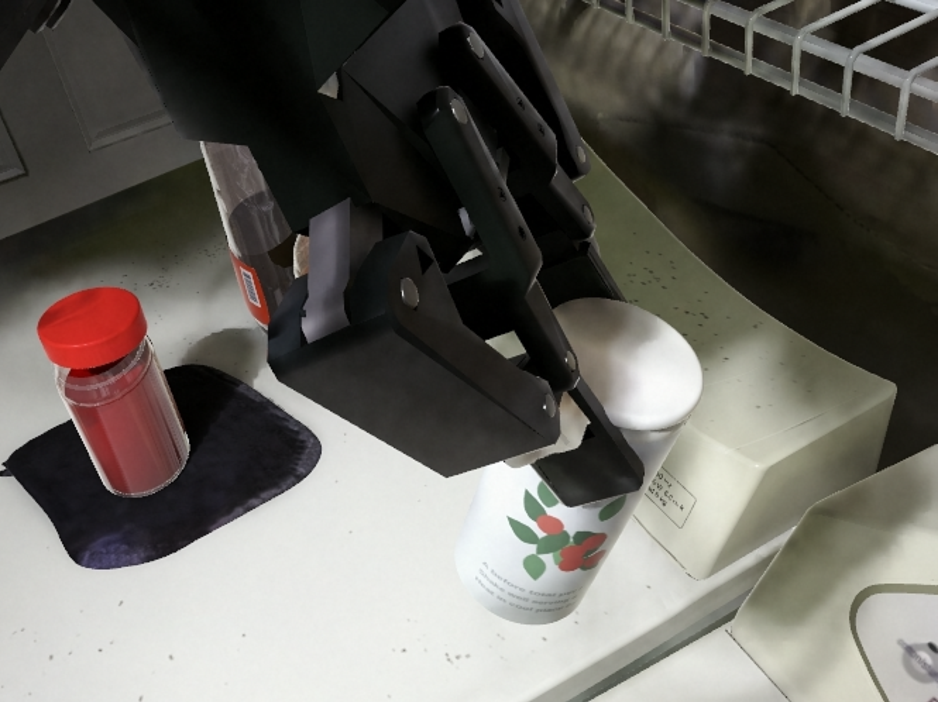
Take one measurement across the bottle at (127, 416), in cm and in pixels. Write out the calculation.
Physical size: about 6.5 cm
Endpoints: (80, 435), (173, 399)
Size in the image = sqrt((173 - 80)^2 + (435 - 399)^2) = 100 px
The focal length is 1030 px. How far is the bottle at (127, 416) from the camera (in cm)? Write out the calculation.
Depth = focal length * physical size / size in the image = 1030 * 6.5 / 100 = 67.0 cm
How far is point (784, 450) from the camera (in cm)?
55.5
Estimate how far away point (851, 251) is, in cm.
88.1
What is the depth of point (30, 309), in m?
0.90
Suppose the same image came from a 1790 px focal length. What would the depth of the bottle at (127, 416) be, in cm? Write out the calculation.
Depth = focal length * physical size / size in the image = 1790 * 6.5 / 100 = 116.3 cm
